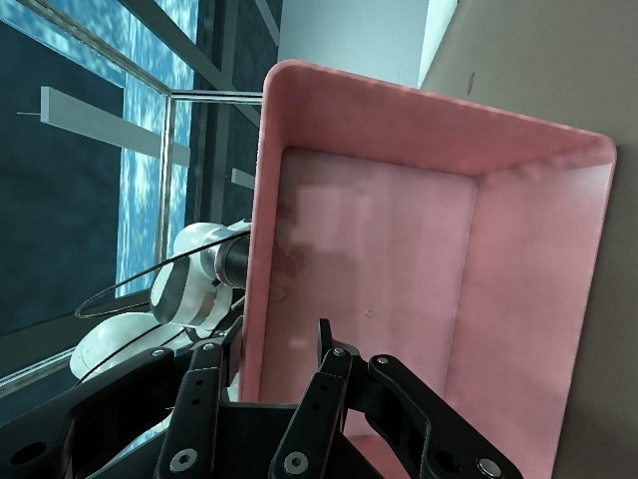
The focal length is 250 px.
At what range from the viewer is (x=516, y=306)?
0.22 metres

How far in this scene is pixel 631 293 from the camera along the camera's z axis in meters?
0.15

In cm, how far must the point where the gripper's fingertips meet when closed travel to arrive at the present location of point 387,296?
13.8

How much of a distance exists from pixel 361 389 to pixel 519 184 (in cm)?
23.5

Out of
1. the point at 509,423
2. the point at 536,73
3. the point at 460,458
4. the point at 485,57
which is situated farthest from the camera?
the point at 485,57

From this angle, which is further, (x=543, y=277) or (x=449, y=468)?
(x=543, y=277)

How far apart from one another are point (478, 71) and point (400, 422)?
550mm

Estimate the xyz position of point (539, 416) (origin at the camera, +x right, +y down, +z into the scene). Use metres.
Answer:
(0.177, 0.142, 0.201)

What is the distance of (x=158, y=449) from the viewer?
0.07 m

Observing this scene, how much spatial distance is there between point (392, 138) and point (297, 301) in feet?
0.54

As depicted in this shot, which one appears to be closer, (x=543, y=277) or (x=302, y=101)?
(x=302, y=101)

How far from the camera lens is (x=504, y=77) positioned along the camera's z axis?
340 millimetres

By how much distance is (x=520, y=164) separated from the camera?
221 millimetres

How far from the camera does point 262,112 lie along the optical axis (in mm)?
123

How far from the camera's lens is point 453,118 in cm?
15.9

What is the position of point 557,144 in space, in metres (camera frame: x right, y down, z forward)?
(0.173, -0.069, 0.181)

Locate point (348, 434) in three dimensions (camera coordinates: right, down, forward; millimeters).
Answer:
(32, 209, 269)

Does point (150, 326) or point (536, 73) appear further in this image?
point (150, 326)

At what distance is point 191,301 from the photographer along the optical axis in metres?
0.38

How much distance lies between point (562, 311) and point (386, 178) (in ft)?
0.58

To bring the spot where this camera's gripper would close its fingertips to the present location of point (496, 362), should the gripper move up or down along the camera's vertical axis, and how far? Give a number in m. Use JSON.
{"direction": "down", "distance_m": 0.057}

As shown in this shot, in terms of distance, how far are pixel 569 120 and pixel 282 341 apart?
327mm

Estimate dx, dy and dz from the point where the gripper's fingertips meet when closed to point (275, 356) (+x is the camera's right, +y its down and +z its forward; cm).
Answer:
(-2.0, 5.5, 8.4)

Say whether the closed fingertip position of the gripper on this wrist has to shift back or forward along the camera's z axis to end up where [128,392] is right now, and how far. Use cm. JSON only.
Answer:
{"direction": "back", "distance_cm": 6.3}

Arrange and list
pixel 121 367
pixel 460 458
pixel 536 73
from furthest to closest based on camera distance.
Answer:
1. pixel 536 73
2. pixel 121 367
3. pixel 460 458

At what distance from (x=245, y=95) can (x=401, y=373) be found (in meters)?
1.37

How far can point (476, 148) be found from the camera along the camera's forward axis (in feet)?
0.65
